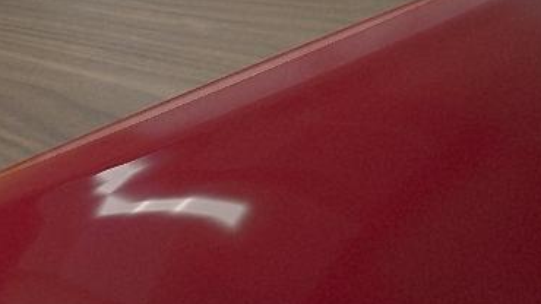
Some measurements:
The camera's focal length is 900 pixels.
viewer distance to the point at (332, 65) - 91mm
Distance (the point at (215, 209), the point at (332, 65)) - 20mm
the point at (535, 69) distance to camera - 90mm
